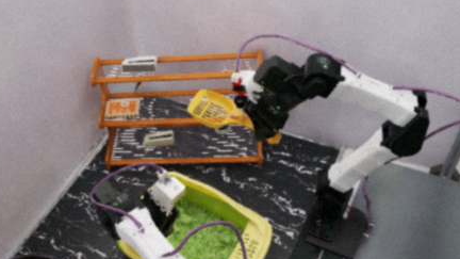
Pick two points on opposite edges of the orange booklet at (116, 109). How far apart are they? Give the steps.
Actual size ≈ 10.7 cm
Opposite edges: (105, 109), (139, 109)
Apparent size = 139 − 105 = 34 px
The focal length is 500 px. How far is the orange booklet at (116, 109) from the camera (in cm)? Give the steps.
Distance = focal length × actual size / apparent size = 500 × 10.7 / 34 = 157.4 cm
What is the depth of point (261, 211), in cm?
142.4
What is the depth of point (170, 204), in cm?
103.8
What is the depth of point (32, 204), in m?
1.471
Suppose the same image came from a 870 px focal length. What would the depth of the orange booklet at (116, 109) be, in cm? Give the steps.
Distance = focal length × actual size / apparent size = 870 × 10.7 / 34 = 273.8 cm
